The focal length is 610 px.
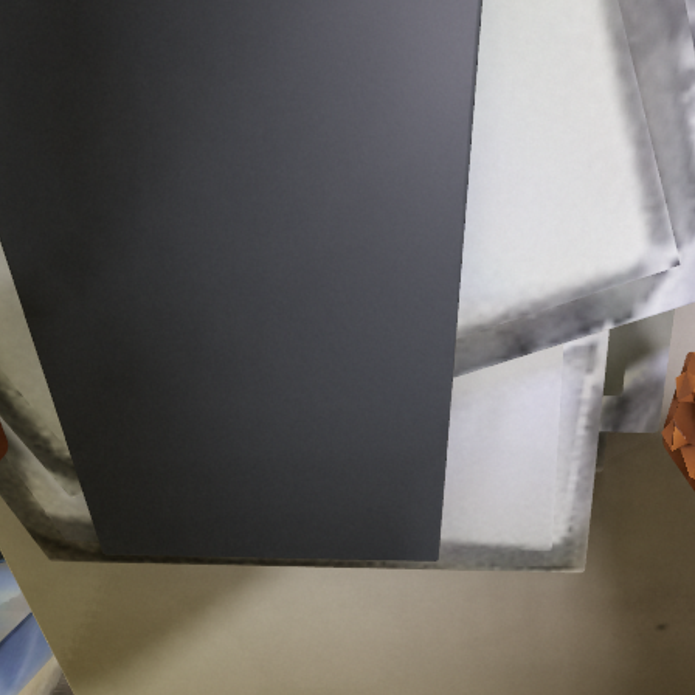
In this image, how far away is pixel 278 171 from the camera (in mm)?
82

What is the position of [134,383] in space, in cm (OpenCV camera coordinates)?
(-3.5, 0.6, 10.1)

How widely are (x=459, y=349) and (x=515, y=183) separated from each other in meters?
0.028

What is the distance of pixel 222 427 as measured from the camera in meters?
0.104

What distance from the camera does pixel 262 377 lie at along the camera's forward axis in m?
0.099

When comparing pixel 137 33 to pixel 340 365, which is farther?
pixel 340 365

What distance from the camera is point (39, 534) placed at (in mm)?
130

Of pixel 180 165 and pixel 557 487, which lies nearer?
pixel 180 165

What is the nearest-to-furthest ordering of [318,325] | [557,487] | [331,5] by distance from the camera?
1. [331,5]
2. [318,325]
3. [557,487]

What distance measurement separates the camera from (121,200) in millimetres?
85

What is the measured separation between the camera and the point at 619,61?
0.075 meters

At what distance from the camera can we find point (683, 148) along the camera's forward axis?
0.080 metres

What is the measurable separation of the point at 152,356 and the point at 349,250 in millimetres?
37

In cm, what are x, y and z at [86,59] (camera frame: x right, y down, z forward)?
(-3.2, -3.6, 7.6)

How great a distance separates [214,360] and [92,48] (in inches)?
1.79

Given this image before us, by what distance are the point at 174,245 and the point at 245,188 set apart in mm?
14

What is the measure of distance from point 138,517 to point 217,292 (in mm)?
52

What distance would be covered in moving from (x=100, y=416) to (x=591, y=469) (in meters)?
0.089

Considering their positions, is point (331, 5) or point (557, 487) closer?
point (331, 5)

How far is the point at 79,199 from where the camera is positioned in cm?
8.5

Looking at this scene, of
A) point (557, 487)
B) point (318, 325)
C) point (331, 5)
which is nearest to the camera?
point (331, 5)

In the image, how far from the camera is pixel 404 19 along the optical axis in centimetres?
7.2

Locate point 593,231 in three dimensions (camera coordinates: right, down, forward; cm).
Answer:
(3.5, -1.7, 8.6)
